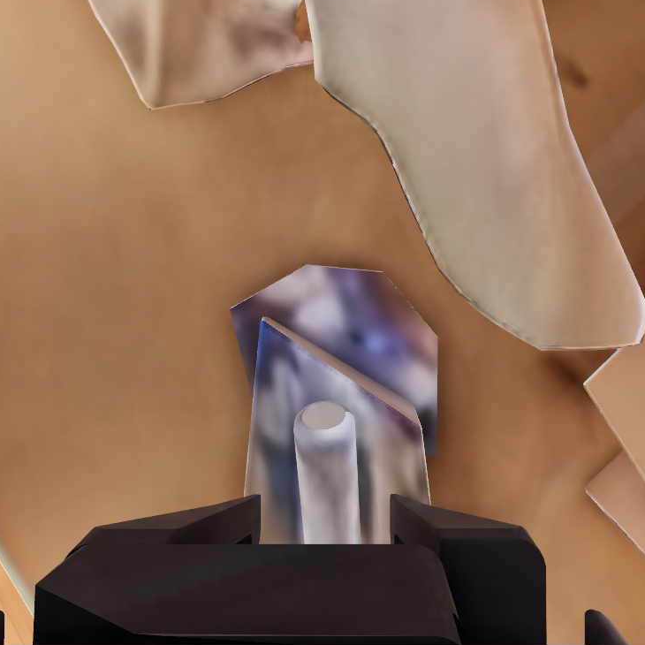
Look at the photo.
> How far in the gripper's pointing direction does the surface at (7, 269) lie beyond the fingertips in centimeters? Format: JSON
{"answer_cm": 4.5}
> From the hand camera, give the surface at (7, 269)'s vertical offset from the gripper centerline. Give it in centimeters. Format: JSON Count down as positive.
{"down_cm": -8.4}
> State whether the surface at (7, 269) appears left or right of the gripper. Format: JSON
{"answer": "left"}
